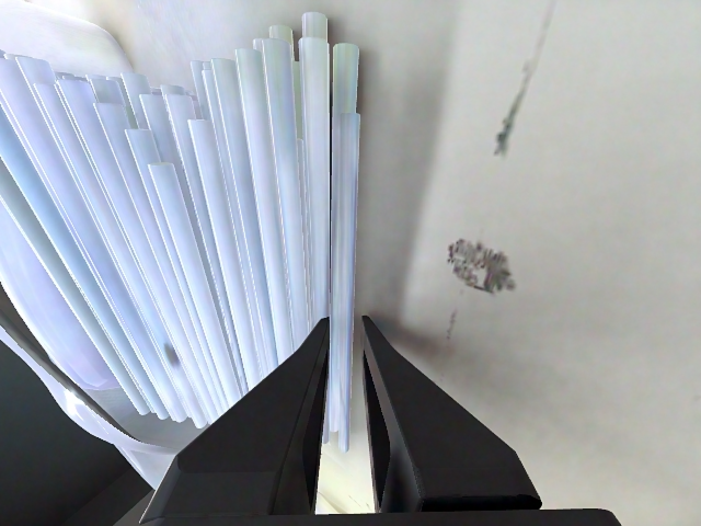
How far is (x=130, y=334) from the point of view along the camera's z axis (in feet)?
0.447

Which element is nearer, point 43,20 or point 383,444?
point 383,444

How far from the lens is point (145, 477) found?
0.801 feet

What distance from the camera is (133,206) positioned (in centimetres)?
9.9

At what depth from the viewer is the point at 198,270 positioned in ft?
0.357

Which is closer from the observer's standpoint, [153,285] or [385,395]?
[385,395]

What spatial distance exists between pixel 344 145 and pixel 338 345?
0.095 m

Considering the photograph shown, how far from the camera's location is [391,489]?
0.056 metres

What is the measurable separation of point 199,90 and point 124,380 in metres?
0.190

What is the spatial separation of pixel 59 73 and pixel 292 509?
18.1cm

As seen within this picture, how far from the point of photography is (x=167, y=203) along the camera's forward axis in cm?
9.2

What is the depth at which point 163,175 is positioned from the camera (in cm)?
8.8

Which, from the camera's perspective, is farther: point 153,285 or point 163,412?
point 163,412

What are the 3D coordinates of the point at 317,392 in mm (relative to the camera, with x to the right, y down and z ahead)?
(-13, 50, 94)

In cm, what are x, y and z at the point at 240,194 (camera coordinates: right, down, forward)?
(-3.8, -2.4, 8.4)

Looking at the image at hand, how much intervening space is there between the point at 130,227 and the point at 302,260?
7.4 centimetres

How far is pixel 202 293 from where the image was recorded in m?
0.113
